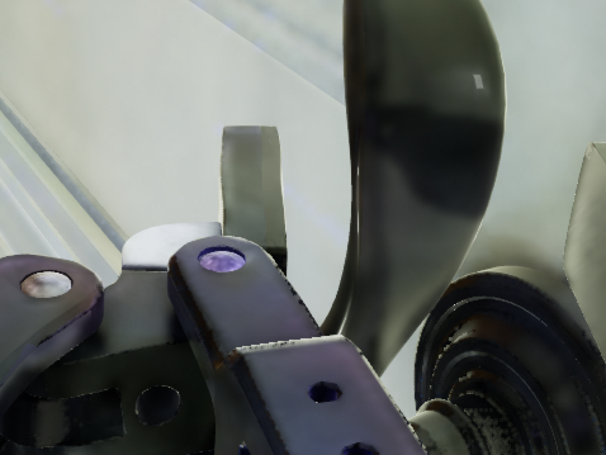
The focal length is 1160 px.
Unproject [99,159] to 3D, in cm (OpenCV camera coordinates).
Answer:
(-7.4, -2.5, 42.1)

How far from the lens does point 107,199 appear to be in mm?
422

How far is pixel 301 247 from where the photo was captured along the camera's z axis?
30.0 cm

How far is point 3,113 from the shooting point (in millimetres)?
522

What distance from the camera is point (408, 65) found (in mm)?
152

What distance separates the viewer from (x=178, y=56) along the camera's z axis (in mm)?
344

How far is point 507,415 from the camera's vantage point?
8.54 inches

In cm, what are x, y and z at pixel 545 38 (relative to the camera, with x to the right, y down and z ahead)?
(4.3, -3.3, 20.8)

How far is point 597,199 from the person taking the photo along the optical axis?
162mm

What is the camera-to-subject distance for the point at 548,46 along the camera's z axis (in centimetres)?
20.8

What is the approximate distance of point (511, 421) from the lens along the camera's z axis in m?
0.216
